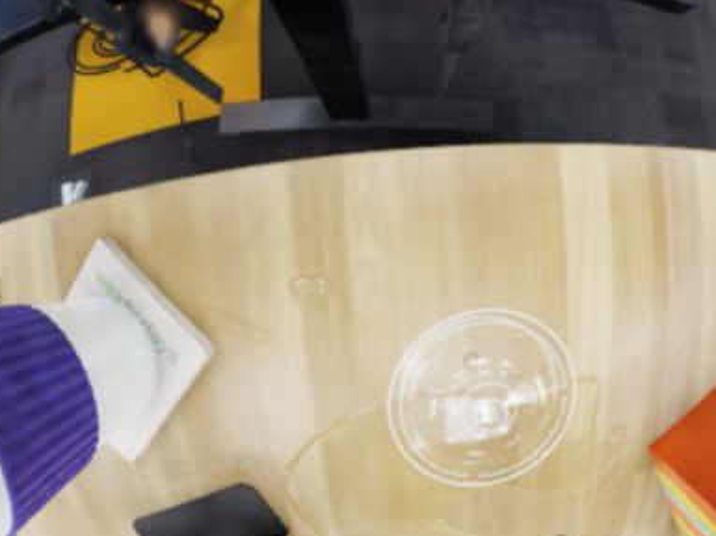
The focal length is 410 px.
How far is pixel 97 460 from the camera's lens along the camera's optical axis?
0.225 m

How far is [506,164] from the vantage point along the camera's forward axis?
0.612ft

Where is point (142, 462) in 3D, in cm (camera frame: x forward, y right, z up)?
(22.0, -14.0, -12.2)

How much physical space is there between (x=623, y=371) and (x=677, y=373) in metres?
0.042

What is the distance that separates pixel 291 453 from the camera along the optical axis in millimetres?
209

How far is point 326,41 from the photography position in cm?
46.2

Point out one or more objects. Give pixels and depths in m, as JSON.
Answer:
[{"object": "clear lid", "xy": [471, 373], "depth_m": 0.178}, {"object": "white cup", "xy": [23, 417], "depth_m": 0.098}, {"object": "white board book", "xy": [151, 306], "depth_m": 0.197}]

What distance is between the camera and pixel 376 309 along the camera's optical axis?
7.80 inches

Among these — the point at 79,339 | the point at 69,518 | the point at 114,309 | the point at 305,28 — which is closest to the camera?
the point at 79,339

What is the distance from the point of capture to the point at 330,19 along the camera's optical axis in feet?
1.323

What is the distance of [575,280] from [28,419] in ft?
0.784

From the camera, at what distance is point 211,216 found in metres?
0.202

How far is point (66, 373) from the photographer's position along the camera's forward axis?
0.126m

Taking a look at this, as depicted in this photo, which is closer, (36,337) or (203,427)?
(36,337)

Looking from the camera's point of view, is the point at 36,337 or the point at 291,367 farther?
the point at 291,367

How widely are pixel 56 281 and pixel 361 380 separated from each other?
7.89 inches

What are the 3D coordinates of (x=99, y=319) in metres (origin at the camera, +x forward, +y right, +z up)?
(0.168, -0.122, -0.023)

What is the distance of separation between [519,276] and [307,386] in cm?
12.0
